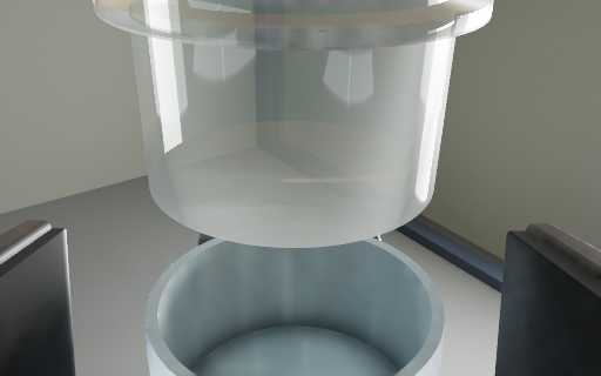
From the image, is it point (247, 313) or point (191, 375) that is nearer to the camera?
point (191, 375)

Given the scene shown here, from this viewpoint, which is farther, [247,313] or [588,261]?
[247,313]

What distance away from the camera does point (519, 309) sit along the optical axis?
85mm

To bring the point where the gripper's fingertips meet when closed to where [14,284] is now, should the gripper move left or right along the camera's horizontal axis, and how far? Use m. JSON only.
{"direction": "left", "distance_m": 0.032}

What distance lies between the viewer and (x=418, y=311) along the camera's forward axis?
0.083m

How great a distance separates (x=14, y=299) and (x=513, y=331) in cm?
6.7

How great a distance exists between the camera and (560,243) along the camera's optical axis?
81 millimetres

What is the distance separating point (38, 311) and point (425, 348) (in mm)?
49

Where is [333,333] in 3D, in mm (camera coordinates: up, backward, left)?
(-24, -100, -5)

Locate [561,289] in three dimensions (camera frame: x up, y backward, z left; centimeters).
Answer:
(-1.2, -7.2, -3.1)

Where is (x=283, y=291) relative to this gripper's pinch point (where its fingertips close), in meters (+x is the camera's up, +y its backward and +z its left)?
(0.003, -0.005, 0.001)

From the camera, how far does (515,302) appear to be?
87 millimetres

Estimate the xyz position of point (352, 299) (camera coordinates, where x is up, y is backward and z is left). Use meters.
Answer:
(-0.017, -0.095, -0.008)

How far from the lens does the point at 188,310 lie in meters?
0.087

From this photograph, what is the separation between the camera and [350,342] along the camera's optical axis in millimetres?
98

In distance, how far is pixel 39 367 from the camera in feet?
0.259

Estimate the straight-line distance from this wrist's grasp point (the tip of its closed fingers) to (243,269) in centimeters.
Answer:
1.0

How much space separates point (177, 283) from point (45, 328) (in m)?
0.018

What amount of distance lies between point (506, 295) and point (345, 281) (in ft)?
0.079

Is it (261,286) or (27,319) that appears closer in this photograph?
(27,319)

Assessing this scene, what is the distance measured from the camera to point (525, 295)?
0.273ft

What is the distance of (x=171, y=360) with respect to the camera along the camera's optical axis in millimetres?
67
